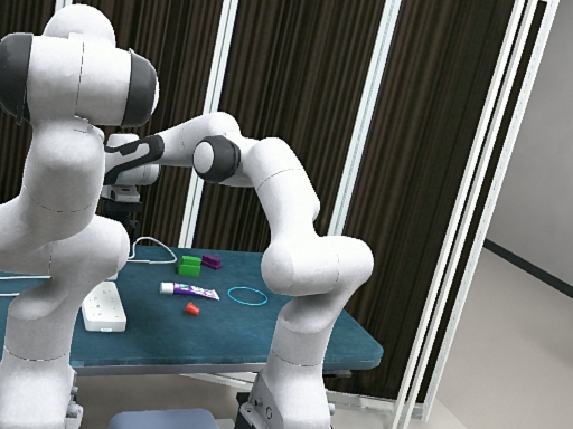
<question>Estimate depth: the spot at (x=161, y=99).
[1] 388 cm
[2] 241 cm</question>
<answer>2</answer>
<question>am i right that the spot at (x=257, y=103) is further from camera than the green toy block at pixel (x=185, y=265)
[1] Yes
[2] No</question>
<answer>1</answer>
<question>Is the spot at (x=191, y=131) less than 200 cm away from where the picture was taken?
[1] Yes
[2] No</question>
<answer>1</answer>
